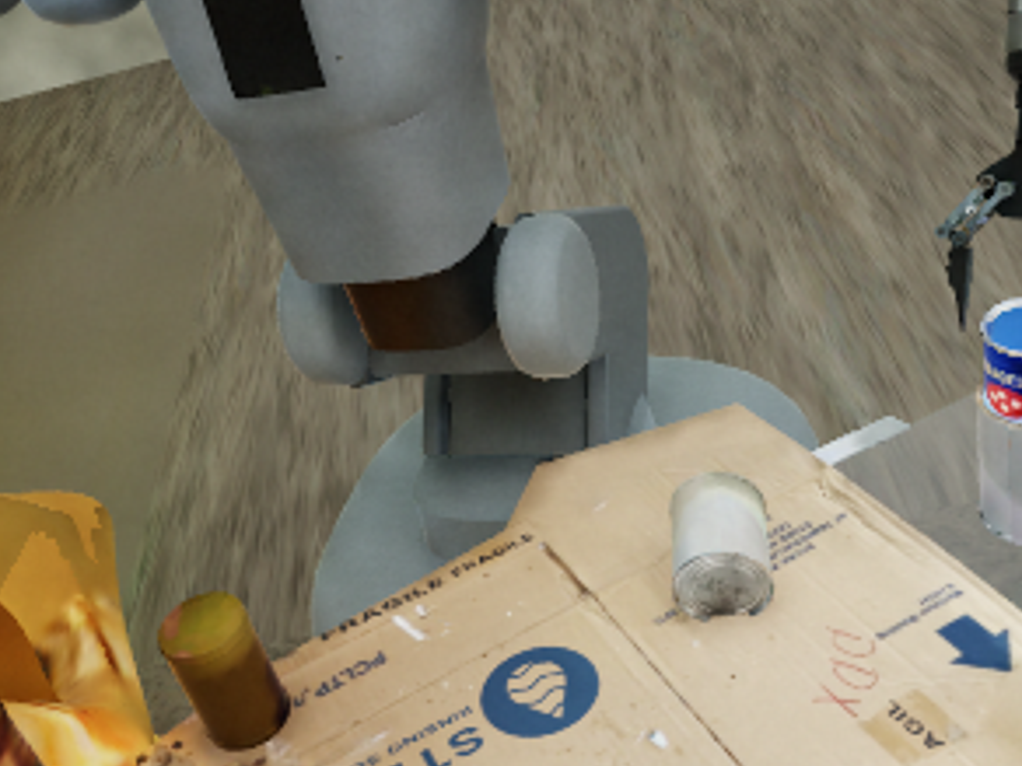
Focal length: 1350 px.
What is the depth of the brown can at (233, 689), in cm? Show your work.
Actual size ~ 12.6 cm
Edge pixels: (188, 598), (261, 744)
Size in the image = sqrt((261 - 188)**2 + (744 - 598)**2) = 163 px
Depth = focal length * actual size / size in the image = 1350 * 12.6 / 163 = 104.4 cm
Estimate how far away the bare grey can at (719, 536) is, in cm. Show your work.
Actual size ~ 11.0 cm
Edge pixels: (717, 472), (723, 614)
Size in the image = sqrt((723 - 717)**2 + (614 - 472)**2) = 142 px
Depth = focal length * actual size / size in the image = 1350 * 11.0 / 142 = 104.6 cm
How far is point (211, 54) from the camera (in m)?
1.001
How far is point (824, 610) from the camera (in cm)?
100.2
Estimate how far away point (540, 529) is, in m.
1.163
